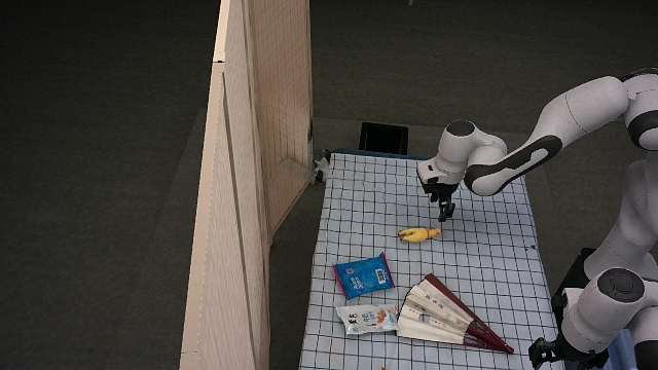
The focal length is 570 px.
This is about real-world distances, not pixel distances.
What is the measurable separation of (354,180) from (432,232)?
33.9 cm

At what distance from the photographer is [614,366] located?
5.202 ft

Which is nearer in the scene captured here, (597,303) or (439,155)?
(597,303)

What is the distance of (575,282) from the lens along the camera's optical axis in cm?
180.9

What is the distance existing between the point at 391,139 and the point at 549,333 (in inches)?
64.69

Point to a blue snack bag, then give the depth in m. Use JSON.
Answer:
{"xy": [376, 279], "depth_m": 1.669}

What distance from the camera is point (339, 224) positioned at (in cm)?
184.8

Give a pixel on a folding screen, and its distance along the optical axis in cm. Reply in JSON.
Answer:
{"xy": [247, 93], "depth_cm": 135.5}

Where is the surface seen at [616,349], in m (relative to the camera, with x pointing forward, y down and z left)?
(1.583, 0.461, -0.802)

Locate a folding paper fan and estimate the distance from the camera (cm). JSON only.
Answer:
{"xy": [442, 317], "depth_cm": 160.6}

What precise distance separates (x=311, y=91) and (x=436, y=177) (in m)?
1.140

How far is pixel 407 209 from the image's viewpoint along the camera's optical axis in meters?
1.908

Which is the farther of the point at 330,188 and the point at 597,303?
the point at 330,188

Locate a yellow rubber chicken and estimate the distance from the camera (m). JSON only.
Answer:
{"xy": [419, 235], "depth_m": 1.791}

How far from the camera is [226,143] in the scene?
884mm

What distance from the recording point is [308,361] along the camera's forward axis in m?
1.520

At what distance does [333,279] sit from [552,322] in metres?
0.643

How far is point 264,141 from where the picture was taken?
223.0 centimetres

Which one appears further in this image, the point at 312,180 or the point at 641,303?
the point at 312,180

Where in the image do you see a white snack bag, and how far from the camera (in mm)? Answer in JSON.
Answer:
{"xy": [388, 320], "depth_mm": 1570}

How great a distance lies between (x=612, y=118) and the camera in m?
1.292

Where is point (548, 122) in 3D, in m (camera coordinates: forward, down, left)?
(1.339, -0.147, -0.518)
